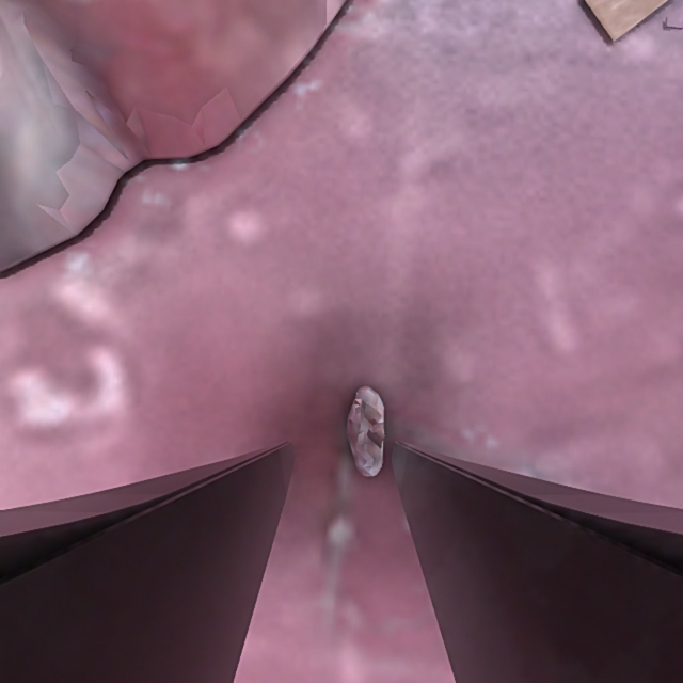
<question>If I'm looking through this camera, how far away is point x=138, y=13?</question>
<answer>3.7 inches</answer>
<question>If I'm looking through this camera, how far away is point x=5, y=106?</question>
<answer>3.4 inches</answer>
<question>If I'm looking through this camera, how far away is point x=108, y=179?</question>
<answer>4.1 inches</answer>
